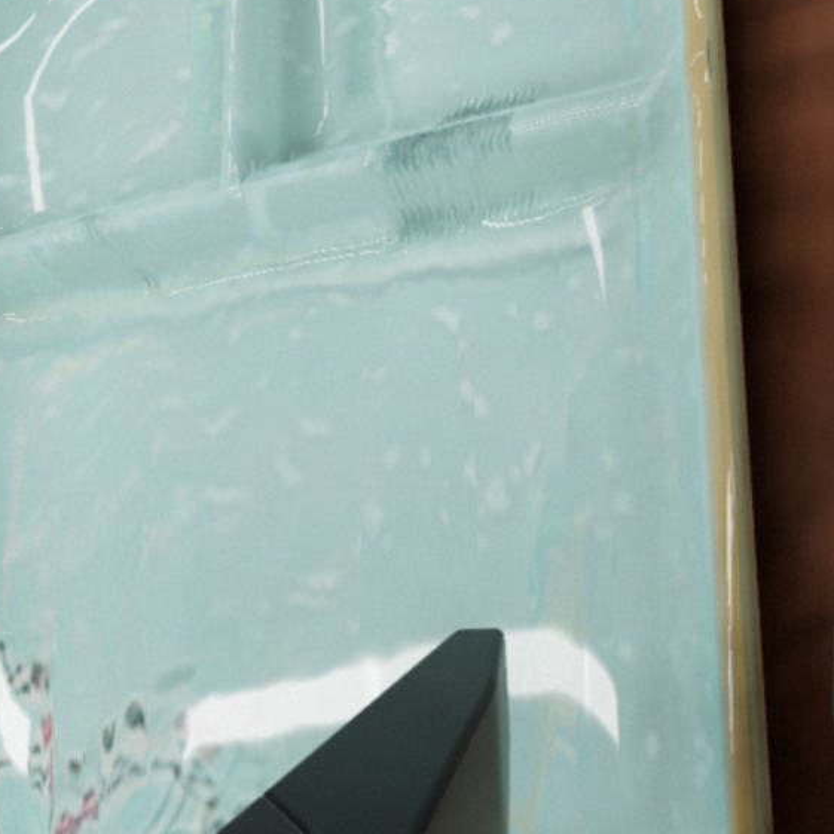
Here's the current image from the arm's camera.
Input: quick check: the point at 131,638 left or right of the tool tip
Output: Left!
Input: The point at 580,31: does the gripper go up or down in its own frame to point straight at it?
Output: Move the gripper up.
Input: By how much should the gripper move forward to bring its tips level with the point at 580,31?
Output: Something like 6.4 centimeters.
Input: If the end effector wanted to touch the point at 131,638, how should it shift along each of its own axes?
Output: Move the gripper 6.6 centimeters left, 2.6 centimeters down and 5.8 centimeters forward.
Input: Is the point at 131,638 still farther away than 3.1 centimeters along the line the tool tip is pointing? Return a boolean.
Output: true
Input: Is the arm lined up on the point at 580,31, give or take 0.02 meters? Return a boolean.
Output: false
